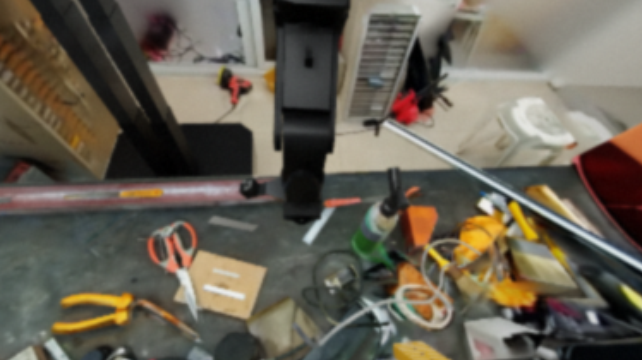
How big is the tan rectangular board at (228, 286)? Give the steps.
Real size ≈ 13.6 cm
Opposite edges: (190, 276), (257, 294)
Apparent size = √((257 - 190)² + (294 - 276)²) = 69 px
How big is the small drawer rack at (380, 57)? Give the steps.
Real size ≈ 64.7 cm
Opposite edges: (370, 119), (392, 3)
Apparent size = √((392 - 370)² + (119 - 3)²) = 118 px
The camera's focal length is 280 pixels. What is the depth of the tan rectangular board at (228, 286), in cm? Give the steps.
Distance from the camera = focal length × real size / apparent size = 280 × 13.6 / 69 = 55.2 cm
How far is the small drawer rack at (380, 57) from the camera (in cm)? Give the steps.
Distance from the camera = focal length × real size / apparent size = 280 × 64.7 / 118 = 153.5 cm
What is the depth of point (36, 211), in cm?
57.8
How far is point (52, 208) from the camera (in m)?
0.573
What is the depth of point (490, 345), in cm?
52.2
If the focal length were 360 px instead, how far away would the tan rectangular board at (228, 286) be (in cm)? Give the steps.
Distance from the camera = focal length × real size / apparent size = 360 × 13.6 / 69 = 71.0 cm
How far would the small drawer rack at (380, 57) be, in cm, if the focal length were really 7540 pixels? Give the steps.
Distance from the camera = focal length × real size / apparent size = 7540 × 64.7 / 118 = 4134.2 cm
